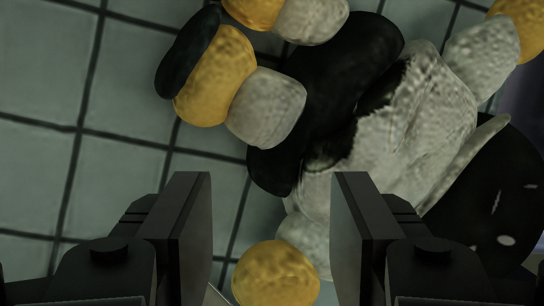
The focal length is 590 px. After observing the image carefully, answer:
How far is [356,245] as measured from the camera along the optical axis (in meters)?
0.09

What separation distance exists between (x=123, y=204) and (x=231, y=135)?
0.171 ft

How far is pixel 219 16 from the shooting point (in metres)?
0.20

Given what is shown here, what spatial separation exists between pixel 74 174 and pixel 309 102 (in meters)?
0.10

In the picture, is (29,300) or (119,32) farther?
(119,32)

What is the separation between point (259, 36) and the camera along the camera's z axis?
239 mm

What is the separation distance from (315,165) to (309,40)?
0.04 meters

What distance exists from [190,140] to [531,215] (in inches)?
5.39

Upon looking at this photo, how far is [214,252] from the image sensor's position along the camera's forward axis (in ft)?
0.86

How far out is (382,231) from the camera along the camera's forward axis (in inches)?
3.46

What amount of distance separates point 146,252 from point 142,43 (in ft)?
0.53

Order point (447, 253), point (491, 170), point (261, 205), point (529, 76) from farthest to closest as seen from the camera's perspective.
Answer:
point (529, 76) > point (261, 205) > point (491, 170) > point (447, 253)

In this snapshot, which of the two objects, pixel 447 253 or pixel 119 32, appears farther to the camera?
pixel 119 32

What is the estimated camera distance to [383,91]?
199 mm

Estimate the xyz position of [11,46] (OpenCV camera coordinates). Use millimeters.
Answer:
(-93, -38, 211)

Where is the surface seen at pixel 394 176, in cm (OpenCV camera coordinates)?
(4.2, 0.8, 20.4)

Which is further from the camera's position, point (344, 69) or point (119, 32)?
point (119, 32)

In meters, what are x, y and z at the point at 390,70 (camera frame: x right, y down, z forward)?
(0.041, -0.029, 0.205)

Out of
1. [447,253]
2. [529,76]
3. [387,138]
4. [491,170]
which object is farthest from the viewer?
[529,76]

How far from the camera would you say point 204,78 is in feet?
0.63

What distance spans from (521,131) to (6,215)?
0.41 metres

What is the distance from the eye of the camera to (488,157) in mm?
219

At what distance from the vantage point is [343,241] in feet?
0.34
